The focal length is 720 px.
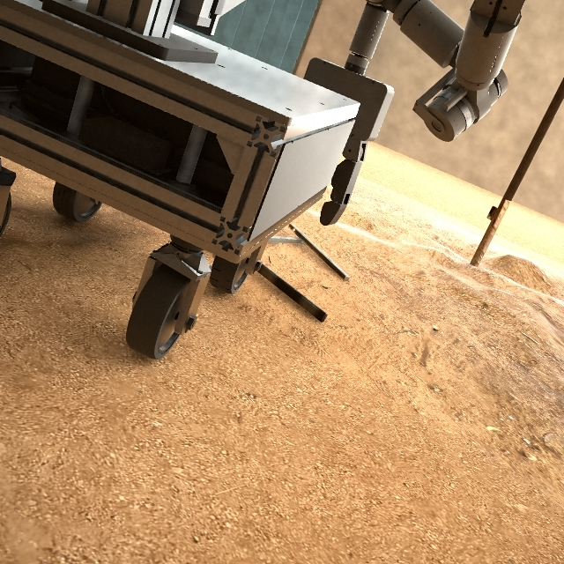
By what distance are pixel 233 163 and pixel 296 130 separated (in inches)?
3.43

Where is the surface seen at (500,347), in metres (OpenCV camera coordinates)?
(0.481, 0.145, 1.579)

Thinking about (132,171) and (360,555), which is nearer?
(360,555)

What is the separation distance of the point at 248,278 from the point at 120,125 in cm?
46.9

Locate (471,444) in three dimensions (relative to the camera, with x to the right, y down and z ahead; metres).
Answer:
(0.298, 0.256, 1.129)

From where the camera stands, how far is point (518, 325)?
1722 mm

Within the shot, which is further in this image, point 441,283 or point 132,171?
point 441,283

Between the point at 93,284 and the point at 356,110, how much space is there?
0.542 meters

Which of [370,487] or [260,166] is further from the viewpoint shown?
[370,487]

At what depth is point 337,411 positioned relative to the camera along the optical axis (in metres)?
1.074

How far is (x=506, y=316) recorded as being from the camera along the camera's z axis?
1.763 m

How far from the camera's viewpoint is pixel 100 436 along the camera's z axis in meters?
0.823

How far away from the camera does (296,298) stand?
1397 mm

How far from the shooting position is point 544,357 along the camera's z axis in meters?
1.636

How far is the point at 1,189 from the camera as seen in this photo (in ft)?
3.363

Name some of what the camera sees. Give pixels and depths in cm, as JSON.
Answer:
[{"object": "grey metal rod", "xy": [330, 262], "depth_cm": 167.5}]

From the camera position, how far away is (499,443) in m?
1.168

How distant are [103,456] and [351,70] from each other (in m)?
0.909
